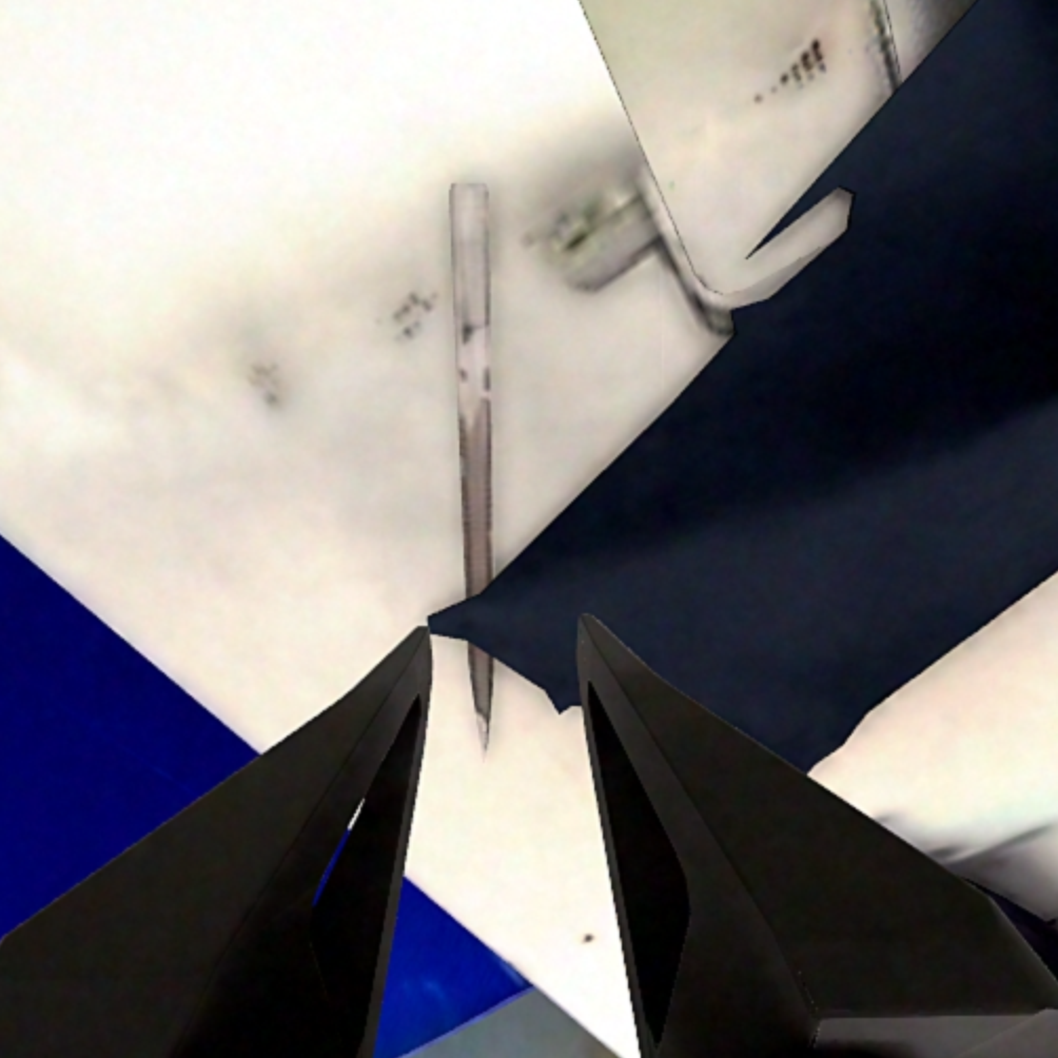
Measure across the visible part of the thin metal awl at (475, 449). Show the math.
True size ≈ 14.0 cm
Edges: (468, 183), (479, 594)
Size in the image = √((479 - 468)² + (594 - 183)²) = 411 px
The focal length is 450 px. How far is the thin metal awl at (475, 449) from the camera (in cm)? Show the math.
Distance = focal length × true size / size in the image = 450 × 14.0 / 411 = 15.3 cm
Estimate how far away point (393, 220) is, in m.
0.13
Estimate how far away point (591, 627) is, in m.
0.10
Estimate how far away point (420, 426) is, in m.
0.16
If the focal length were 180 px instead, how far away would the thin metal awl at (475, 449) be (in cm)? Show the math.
Distance = focal length × true size / size in the image = 180 × 14.0 / 411 = 6.1 cm
